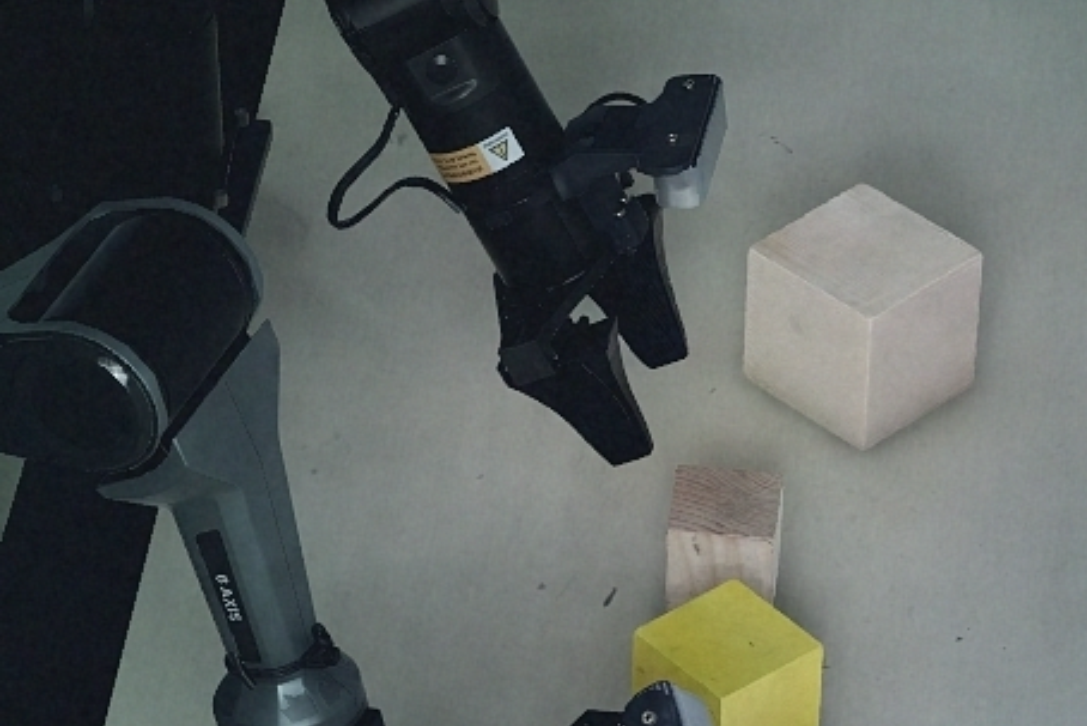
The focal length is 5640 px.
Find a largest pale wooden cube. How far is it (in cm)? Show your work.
Location: (884, 312)
Opposite edges: (802, 414), (921, 215)
Apparent size = √((921 − 802)² + (414 − 215)²) = 232 px
Actual size ≈ 11.1 cm
Depth = focal length × actual size / apparent size = 5640 × 11.1 / 232 = 269.8 cm
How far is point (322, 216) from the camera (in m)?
2.83
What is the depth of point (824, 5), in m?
2.99
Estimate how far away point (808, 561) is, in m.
2.62
